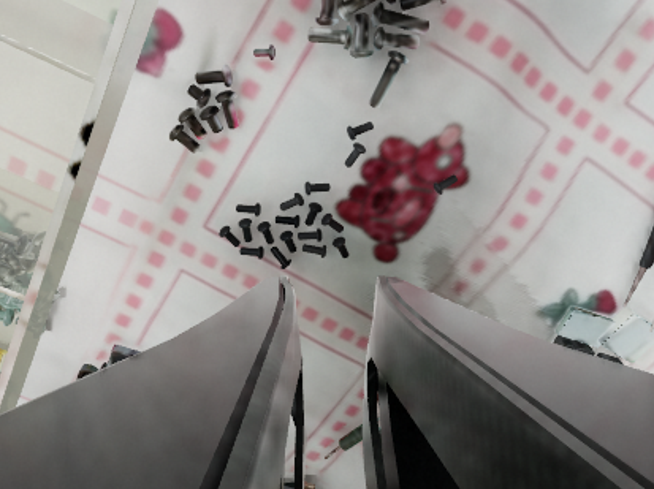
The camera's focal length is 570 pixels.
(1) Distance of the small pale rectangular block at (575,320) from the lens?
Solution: 15.7 cm.
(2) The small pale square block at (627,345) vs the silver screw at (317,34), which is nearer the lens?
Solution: The silver screw.
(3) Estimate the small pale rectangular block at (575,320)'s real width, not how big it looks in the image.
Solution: 1.3 cm.
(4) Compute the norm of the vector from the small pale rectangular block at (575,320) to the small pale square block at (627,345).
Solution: 1.7 cm.
